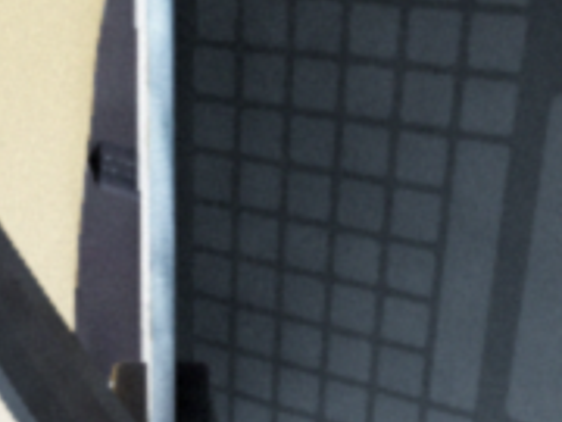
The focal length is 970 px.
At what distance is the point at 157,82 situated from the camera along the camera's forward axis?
13.4 cm

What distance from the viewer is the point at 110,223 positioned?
375 millimetres

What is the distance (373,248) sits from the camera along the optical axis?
318 millimetres

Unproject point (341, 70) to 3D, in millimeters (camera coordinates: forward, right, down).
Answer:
(304, 18, -43)

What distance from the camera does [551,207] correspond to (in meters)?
0.289

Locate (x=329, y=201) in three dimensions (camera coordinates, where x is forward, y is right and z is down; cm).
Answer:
(31.9, 1.5, -0.3)

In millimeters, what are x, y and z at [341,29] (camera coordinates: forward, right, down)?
(300, 18, -55)

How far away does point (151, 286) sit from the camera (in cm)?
14.3

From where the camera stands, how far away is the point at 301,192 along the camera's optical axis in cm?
32.3

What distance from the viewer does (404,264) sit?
12.39 inches

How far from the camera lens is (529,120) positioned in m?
0.285

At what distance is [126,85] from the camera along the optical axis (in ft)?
1.154

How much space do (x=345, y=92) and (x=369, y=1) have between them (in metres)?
0.029
